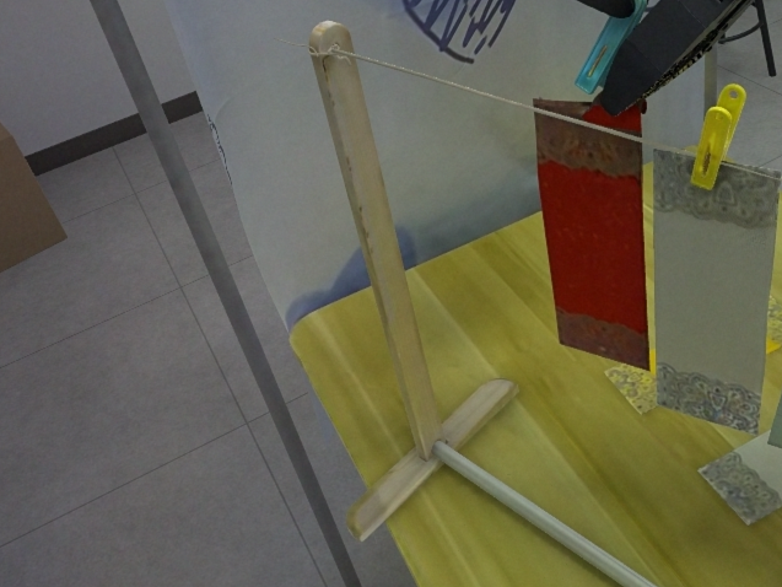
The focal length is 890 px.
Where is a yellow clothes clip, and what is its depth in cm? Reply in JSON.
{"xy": [711, 147], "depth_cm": 46.0}
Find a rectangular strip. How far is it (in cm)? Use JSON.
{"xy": [727, 371], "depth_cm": 56.1}
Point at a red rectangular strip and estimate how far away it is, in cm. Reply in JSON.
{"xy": [602, 252], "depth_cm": 57.5}
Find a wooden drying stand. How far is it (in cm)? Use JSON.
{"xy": [411, 475], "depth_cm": 85.0}
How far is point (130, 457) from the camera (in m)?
1.97
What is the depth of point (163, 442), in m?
1.99
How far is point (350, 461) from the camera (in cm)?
185.3
